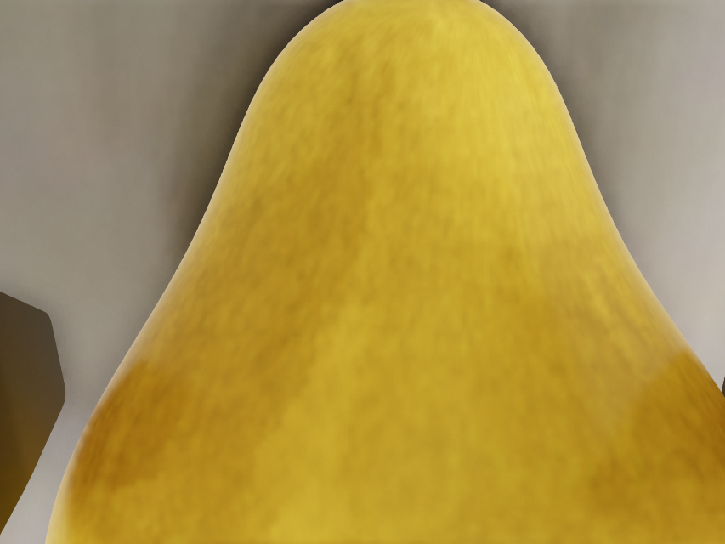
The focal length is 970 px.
the spot at [48, 190] distance from lens (centimetres):
11.7
Euclidean the spot at [19, 467]–the spot at [48, 190] (centimetres):
3.6
viewer distance to the spot at [352, 230] (centimetres):
8.3
distance from camera to the spot at [605, 400] (centimetres):
7.9
estimated depth of the spot at [38, 405] (centimetres):
10.2
depth of the spot at [262, 26] (centimetres):
10.9
further back: the spot at [19, 467] or the spot at [543, 522]:
spot at [19, 467]
